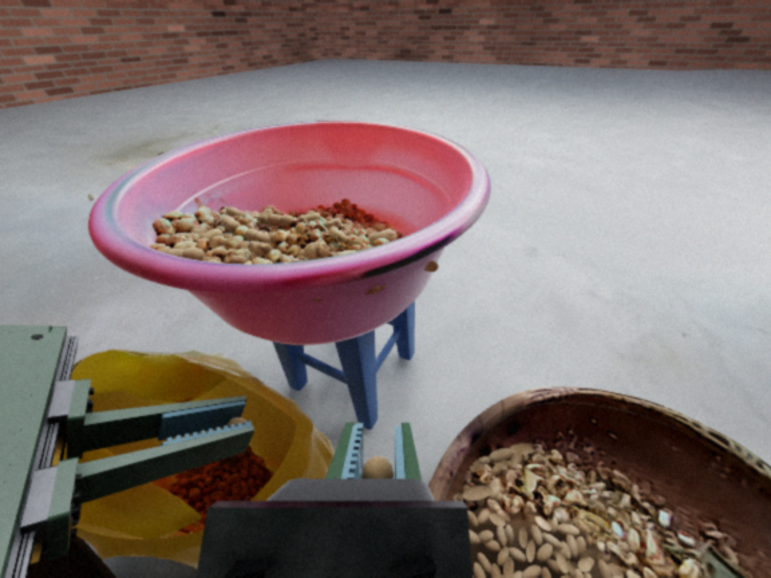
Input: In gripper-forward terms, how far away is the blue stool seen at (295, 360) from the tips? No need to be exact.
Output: ~16 in
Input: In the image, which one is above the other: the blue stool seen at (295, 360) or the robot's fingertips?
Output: the blue stool seen at (295, 360)
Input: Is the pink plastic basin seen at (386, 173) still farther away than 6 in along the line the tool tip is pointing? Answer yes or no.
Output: yes
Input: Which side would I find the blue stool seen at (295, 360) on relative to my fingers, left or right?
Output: left
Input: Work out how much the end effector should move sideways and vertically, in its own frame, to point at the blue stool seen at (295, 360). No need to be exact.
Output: 7 in to the left; 4 in down
